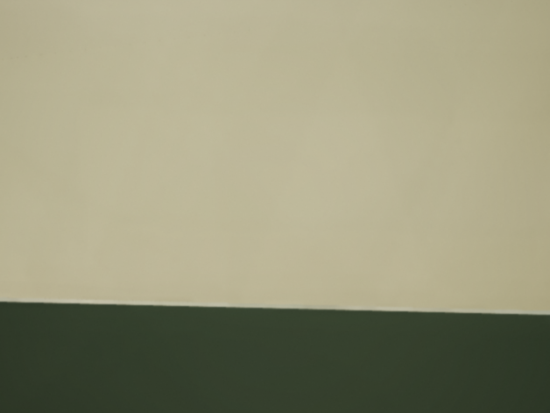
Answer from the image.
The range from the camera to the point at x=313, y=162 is 2 centimeters.
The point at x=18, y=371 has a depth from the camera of 3 centimeters.
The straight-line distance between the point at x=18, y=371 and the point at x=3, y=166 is 1 centimeter.
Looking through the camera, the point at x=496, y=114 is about 2 centimeters away.
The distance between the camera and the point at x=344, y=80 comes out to 2 centimeters.
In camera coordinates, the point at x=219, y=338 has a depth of 3 centimeters.
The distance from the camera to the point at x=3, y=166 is 2 centimeters.
